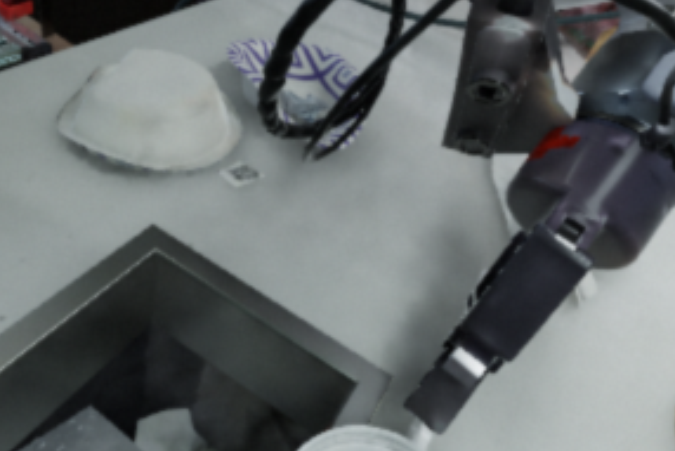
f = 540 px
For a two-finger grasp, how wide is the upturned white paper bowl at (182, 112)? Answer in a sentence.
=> The upturned white paper bowl at (182, 112) has a width of 14.2 cm.
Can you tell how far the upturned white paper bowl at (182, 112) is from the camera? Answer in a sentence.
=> The camera sees the upturned white paper bowl at (182, 112) at a depth of 40.5 cm.
